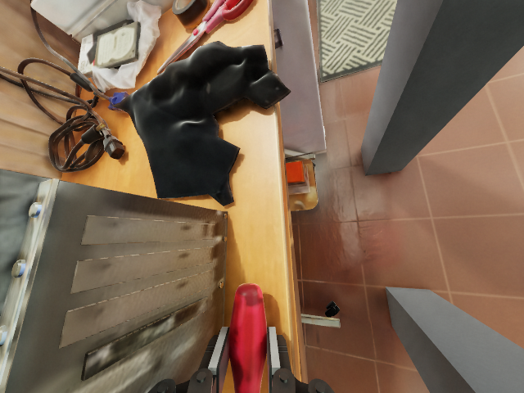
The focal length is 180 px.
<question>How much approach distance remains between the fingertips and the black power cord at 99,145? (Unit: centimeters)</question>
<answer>17.8 cm</answer>
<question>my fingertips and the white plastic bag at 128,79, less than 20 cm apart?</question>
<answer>no</answer>
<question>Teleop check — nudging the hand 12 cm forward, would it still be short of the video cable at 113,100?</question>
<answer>yes</answer>
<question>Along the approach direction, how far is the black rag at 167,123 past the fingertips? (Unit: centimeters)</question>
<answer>7.6 cm</answer>
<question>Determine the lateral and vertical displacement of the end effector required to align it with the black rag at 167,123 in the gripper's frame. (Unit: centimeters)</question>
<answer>10.5 cm left, then 20.5 cm up</answer>
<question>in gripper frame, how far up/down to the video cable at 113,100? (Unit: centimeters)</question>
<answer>28.9 cm up</answer>
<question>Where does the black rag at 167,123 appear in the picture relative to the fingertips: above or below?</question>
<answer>above</answer>
